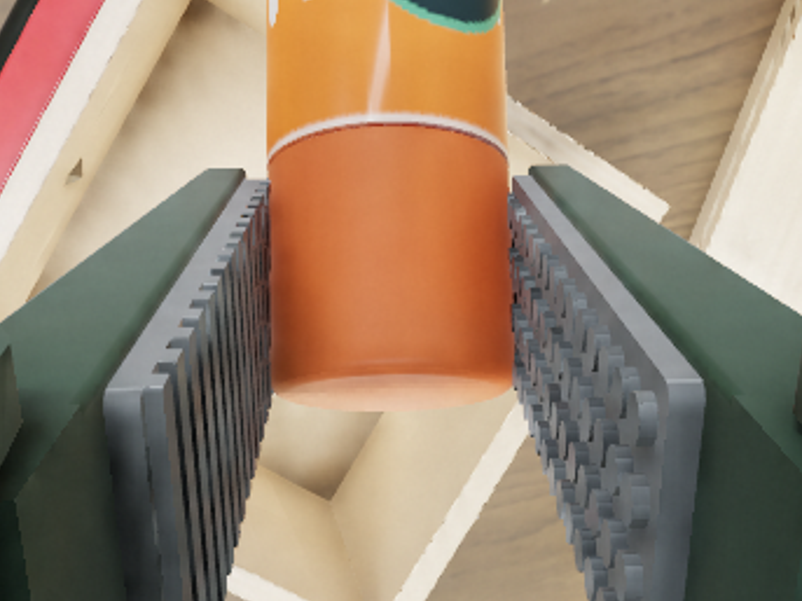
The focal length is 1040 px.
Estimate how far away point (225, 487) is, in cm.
7.7
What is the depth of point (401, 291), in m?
0.103
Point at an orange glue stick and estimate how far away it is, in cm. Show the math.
Location: (370, 36)
Edge pixels: (266, 8), (502, 8)
Size in the image = 502 - 266 = 236 px
True size ≈ 2.6 cm
Depth = focal length * true size / size in the image = 1040 * 2.6 / 236 = 11.5 cm
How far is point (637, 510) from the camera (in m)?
0.059
